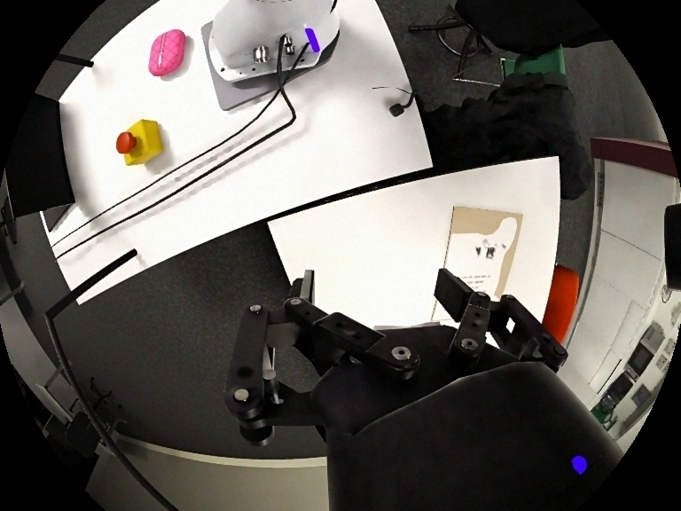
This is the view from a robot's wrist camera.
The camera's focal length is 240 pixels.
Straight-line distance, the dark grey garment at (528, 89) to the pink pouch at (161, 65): 87.5cm.
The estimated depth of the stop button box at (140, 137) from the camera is 28.4cm.
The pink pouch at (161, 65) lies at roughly 24.9cm from the camera.
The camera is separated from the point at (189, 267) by 123.7cm.
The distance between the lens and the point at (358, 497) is 2.8cm.
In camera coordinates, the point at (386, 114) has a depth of 36.1cm.
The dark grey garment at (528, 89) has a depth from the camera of 40.2cm.
